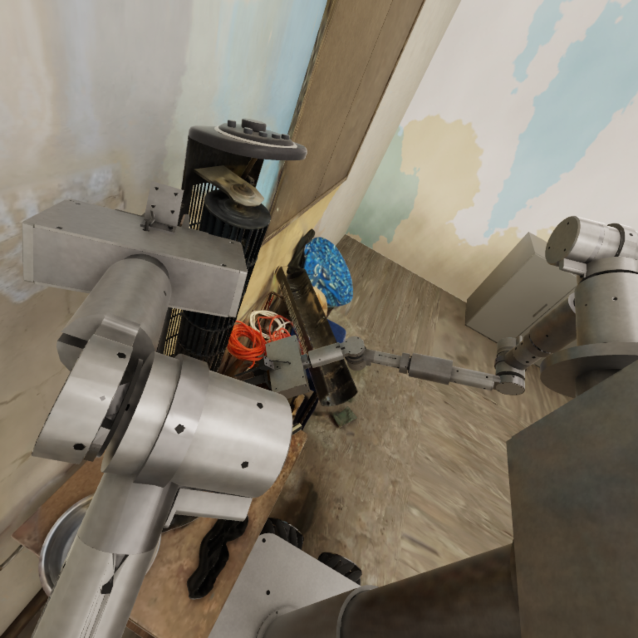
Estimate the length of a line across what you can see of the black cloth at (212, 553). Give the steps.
Physical size ≈ 6.3 cm
Opposite edges: (200, 546), (227, 561)
Size in pixels = √((227 - 200)² + (561 - 546)²) = 31 px
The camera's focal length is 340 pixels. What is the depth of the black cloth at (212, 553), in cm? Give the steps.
Distance from the camera = focal length · physical size / size in pixels = 340 · 6.3 / 31 = 69.1 cm
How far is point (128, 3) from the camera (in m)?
0.371
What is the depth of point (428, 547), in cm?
163.9
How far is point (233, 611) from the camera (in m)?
1.008
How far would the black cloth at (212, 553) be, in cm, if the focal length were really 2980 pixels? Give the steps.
Distance from the camera = focal length · physical size / size in pixels = 2980 · 6.3 / 31 = 605.6 cm
